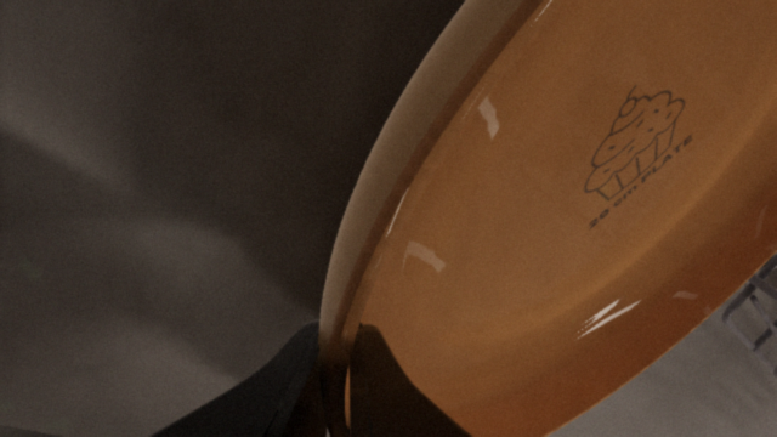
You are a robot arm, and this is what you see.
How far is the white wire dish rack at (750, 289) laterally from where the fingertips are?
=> right by 159 mm
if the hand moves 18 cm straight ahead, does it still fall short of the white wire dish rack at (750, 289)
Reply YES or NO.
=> NO
